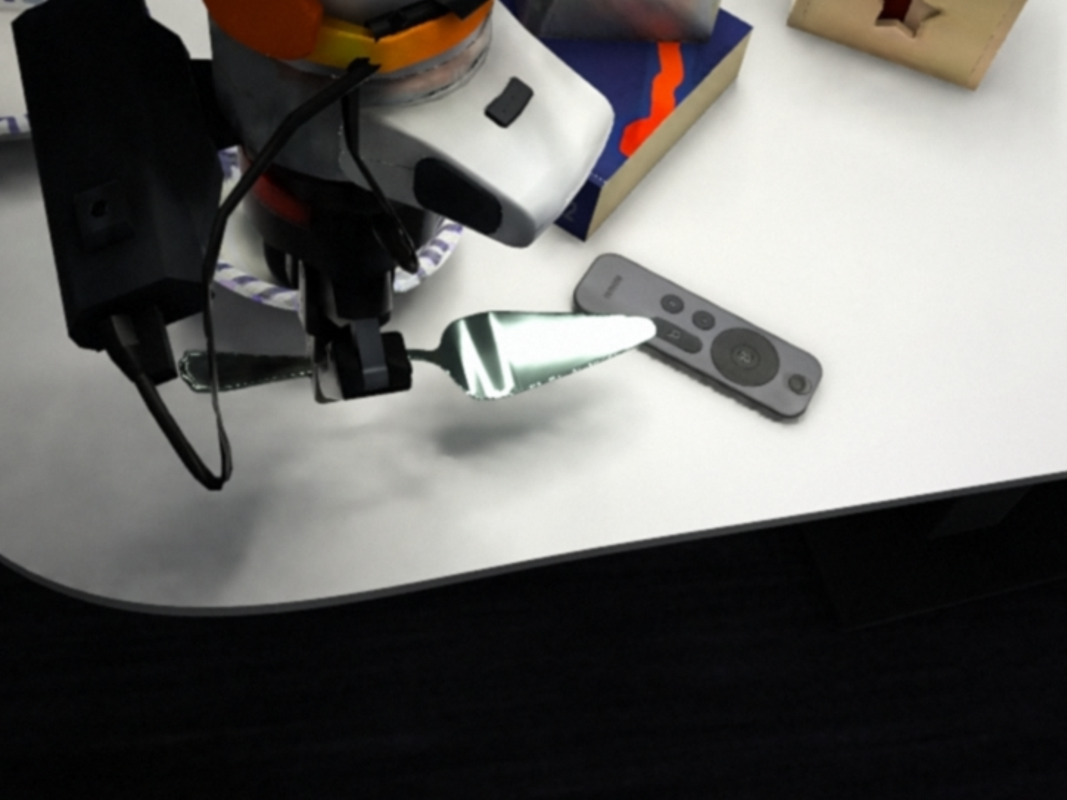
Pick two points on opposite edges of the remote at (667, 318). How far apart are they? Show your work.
Physical size ≈ 14.2 cm
Endpoints: (583, 274), (813, 395)
Size in pixels = √((813 − 583)² + (395 − 274)²) = 260 px
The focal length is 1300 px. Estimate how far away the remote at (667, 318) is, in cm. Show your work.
Distance = focal length × physical size / size in pixels = 1300 × 14.2 / 260 = 71.0 cm
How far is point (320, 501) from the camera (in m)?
0.606
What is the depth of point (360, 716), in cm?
132.9
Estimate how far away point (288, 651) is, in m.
1.348
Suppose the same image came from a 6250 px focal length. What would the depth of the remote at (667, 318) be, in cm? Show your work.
Distance = focal length × physical size / size in pixels = 6250 × 14.2 / 260 = 341.3 cm
